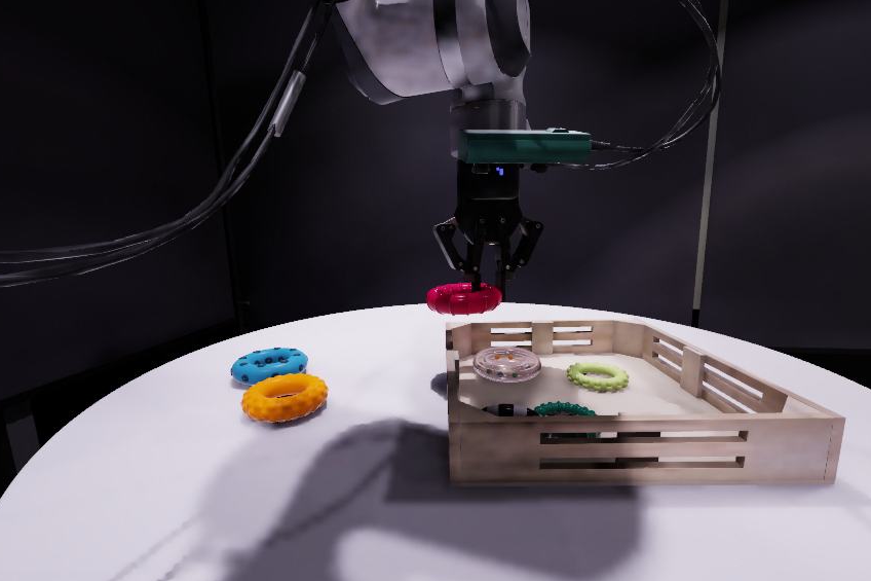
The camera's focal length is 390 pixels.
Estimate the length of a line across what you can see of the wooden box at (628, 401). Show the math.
True span ≈ 27.6 cm
Edges: (447, 403), (810, 400)
Span in pixels = √((810 − 447)² + (403 − 400)²) = 363 px
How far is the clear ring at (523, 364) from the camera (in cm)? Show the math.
True span ≈ 8.3 cm
Edges: (472, 364), (541, 364)
Span in pixels = 541 − 472 = 69 px
Distance = focal length × true span ÷ span in pixels = 390 × 8.3 ÷ 69 = 46.9 cm
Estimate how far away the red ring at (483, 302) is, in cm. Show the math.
True span ≈ 9.1 cm
Edges: (426, 299), (502, 299)
Span in pixels = 502 − 426 = 76 px
Distance = focal length × true span ÷ span in pixels = 390 × 9.1 ÷ 76 = 46.7 cm
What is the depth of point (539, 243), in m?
1.556
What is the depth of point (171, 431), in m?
0.385
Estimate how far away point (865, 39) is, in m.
1.270
